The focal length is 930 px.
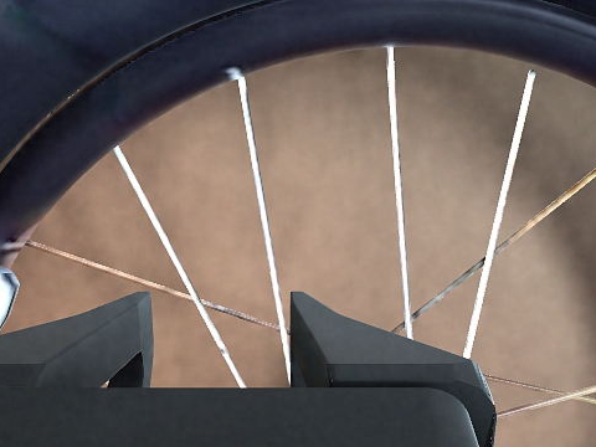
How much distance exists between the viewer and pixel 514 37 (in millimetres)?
278

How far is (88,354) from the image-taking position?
13.4 cm

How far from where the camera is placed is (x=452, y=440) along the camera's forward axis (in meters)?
0.10

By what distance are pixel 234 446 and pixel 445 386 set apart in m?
0.03

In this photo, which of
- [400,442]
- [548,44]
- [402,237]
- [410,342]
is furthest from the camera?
[402,237]

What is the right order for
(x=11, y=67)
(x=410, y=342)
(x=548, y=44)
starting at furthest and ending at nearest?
1. (x=548, y=44)
2. (x=11, y=67)
3. (x=410, y=342)

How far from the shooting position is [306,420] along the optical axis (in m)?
0.10

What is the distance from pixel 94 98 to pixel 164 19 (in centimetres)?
3.2

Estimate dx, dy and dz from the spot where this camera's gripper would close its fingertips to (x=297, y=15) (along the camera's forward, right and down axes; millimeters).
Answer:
(80, 16, -80)

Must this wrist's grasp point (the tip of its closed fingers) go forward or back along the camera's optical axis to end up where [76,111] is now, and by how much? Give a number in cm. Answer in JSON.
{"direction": "forward", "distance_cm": 8.3}

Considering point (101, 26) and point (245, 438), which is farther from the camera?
point (101, 26)

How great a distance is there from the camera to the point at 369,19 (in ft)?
0.89

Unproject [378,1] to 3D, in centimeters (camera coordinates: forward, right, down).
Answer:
(27.0, 2.3, -6.4)

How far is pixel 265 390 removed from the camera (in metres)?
0.11

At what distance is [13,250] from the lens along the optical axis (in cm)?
29.2

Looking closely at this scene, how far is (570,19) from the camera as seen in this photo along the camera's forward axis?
276mm

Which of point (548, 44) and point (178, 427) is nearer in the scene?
point (178, 427)

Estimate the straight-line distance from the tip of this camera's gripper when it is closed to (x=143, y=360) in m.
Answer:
0.02

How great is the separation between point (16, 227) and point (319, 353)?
7.39 inches

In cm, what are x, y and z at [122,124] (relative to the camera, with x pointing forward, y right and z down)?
(27.7, -5.3, -3.0)

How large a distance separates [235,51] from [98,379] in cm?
15.1

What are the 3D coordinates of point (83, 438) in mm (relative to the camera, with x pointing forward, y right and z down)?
(102, -24, 24)

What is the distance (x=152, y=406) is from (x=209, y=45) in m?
0.18

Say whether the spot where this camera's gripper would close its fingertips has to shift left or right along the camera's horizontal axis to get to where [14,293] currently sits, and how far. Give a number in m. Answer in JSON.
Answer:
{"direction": "left", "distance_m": 0.073}

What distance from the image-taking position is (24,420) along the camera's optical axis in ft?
0.34

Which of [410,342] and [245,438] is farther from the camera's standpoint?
[410,342]
